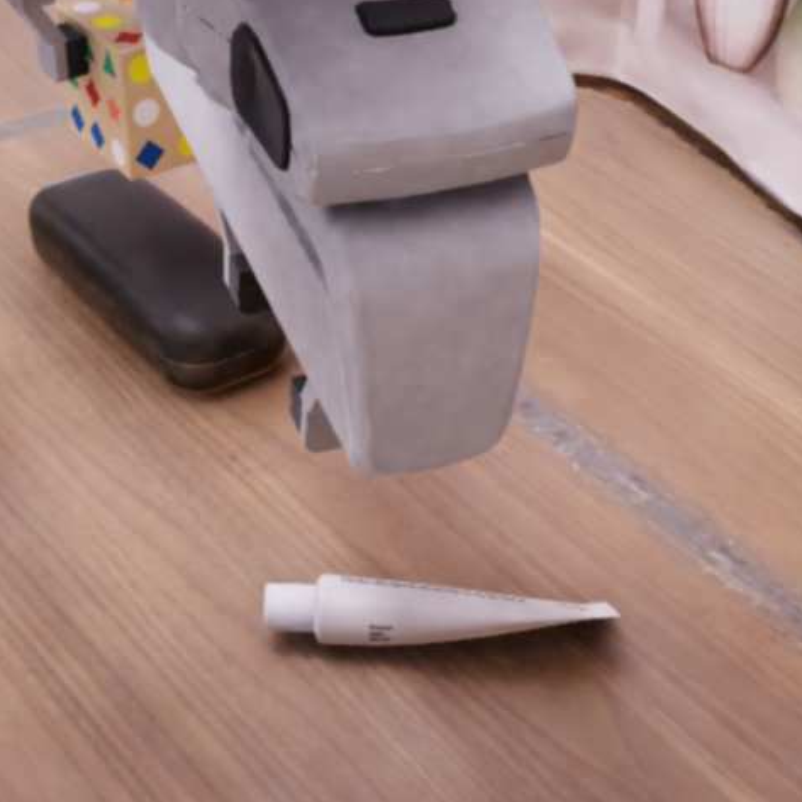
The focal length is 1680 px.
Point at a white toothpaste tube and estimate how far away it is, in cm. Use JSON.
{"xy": [450, 609], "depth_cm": 57.7}
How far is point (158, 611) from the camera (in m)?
0.610
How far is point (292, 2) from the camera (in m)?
0.357
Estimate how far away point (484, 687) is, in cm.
57.8
